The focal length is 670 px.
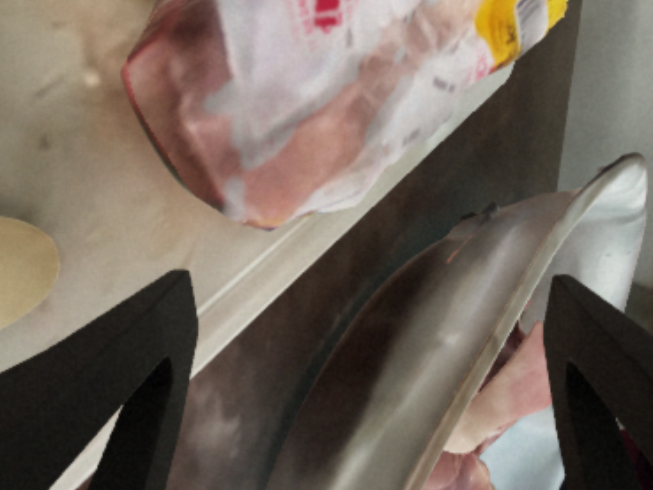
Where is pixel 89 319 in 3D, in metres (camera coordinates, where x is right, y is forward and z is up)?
(-0.077, 0.233, -0.023)

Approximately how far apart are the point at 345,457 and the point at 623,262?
36.5 centimetres

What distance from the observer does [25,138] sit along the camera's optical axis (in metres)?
0.189

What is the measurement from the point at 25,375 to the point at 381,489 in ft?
0.807

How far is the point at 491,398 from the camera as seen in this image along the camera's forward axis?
0.381 metres

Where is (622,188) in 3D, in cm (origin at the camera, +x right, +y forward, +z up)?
(20.7, 44.8, 4.0)

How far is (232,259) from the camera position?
0.920 feet

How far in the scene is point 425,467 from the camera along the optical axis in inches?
10.87

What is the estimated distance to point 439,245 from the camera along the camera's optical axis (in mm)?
405

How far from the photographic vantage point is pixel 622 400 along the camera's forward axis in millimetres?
82

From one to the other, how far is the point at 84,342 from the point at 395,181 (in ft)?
0.953

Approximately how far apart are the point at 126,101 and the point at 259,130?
4.2 centimetres

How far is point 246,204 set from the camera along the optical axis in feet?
0.739

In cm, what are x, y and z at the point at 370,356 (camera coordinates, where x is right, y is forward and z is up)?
(2.4, 34.7, -5.5)

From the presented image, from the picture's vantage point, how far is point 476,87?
1.330 feet

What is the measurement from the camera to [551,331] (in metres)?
0.113
